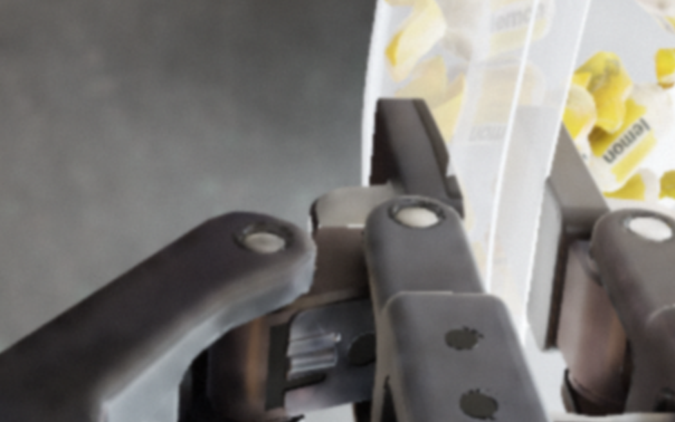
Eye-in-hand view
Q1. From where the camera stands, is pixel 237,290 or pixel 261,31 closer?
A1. Pixel 237,290

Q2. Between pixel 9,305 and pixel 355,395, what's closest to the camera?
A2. Pixel 355,395

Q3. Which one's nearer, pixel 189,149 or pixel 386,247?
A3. Pixel 386,247

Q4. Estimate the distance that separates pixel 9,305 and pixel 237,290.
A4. About 0.096 m

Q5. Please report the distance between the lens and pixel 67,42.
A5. About 0.174 m

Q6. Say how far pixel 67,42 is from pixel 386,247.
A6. About 0.082 m

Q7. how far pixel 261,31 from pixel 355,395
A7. About 0.092 m

